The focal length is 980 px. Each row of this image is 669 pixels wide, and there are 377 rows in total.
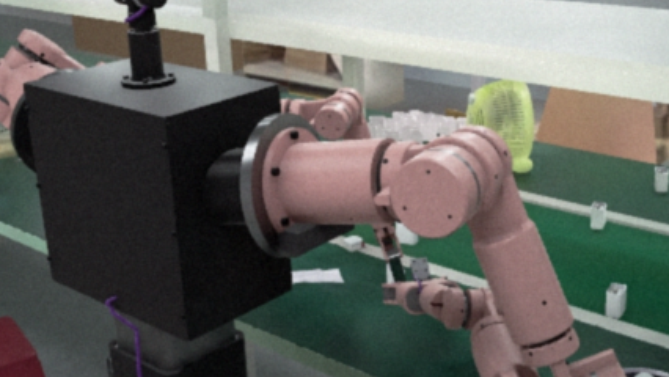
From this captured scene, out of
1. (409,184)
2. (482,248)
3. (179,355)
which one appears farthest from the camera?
(179,355)

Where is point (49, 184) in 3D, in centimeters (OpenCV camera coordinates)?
(-37.3, -0.5, 128.8)

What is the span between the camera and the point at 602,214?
2.035 m

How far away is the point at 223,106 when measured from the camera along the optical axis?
1.135m

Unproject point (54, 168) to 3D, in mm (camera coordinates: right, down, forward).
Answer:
(-361, -26, 1268)

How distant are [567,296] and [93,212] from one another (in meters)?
0.919

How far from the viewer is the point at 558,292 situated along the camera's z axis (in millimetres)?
1066

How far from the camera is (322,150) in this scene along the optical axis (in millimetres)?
1073

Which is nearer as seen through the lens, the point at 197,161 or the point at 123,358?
the point at 197,161

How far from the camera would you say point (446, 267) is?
1912 mm

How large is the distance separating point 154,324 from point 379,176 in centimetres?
36.7

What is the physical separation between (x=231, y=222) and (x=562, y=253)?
38.85 inches

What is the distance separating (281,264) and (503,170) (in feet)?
1.175

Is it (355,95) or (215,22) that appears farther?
(215,22)

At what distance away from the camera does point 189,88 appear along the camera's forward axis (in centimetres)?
119.2

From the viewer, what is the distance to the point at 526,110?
2.323m

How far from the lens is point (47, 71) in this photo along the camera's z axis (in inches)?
58.06
